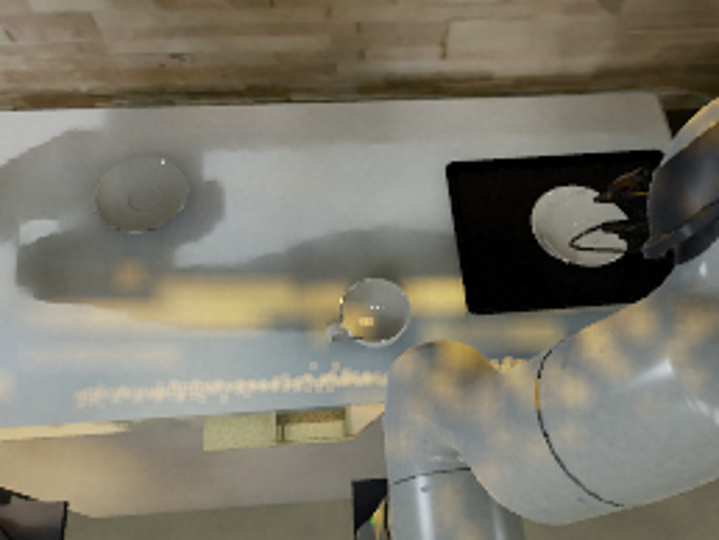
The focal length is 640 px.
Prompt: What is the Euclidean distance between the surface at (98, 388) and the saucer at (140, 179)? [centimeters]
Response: Just about 37.7 cm.

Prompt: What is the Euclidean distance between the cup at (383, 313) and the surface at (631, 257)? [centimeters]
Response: Just about 43.0 cm.

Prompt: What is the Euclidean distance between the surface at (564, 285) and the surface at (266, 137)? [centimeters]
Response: Just about 59.4 cm.

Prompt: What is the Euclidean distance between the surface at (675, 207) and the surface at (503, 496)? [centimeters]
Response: Just about 20.9 cm.

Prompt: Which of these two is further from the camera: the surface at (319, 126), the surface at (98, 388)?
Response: The surface at (319, 126) is deeper.

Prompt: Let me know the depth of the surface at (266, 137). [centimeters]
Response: The surface at (266, 137) sits about 119.8 cm away.

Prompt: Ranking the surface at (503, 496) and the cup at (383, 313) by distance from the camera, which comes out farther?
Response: The cup at (383, 313), I'd say.

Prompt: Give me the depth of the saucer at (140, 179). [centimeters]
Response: Close to 115.0 cm.

